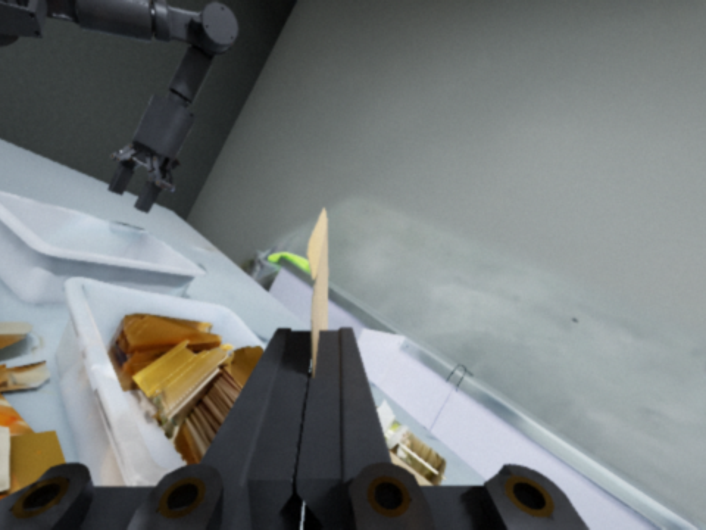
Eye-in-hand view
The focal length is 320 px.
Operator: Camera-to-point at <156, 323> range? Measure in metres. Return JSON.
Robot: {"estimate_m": 0.406}
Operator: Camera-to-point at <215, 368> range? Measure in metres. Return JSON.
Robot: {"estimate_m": 0.367}
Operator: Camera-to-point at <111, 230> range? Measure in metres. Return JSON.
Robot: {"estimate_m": 0.669}
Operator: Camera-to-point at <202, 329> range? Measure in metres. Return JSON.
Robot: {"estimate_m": 0.487}
